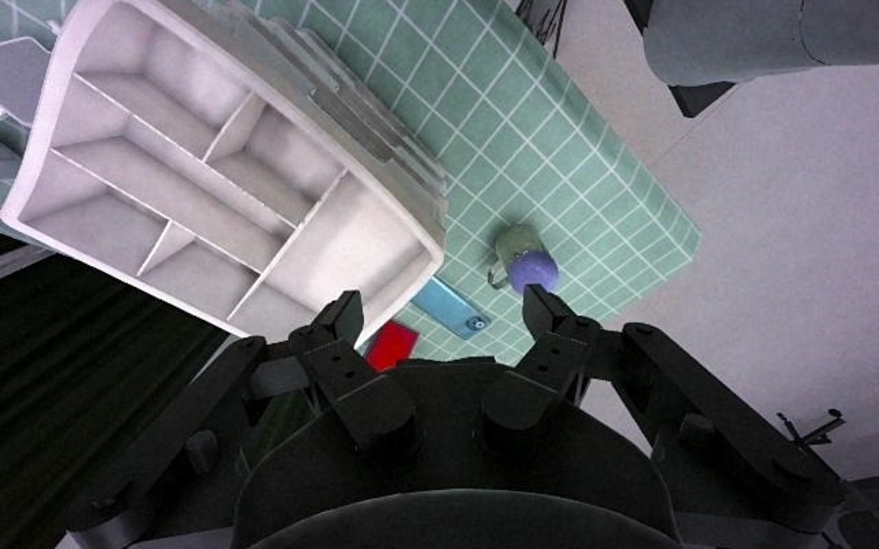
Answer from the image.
Approach-axis distance from fingertips to the smartphone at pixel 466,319, please. Measure in metres.
0.325 m.
Are my finger tips less than 0.16 m off from the metal cup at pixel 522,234?
No.
sideways offset the smartphone vs gripper
Measure in metres.
0.052 m to the right.
How far does the TCP still need to travel forward to reach the level of the spot at pixel 221,73 in metres?
0.056 m.
displacement to the spot at pixel 4,206, fingertip origin, gripper axes
Measure in metres.
0.245 m to the left, then 0.047 m up, then 0.023 m forward.
camera image wise should i go up or down to be aiming at the smartphone
Down.
Up or down in the image to point at the spot at pixel 221,73?
Up.
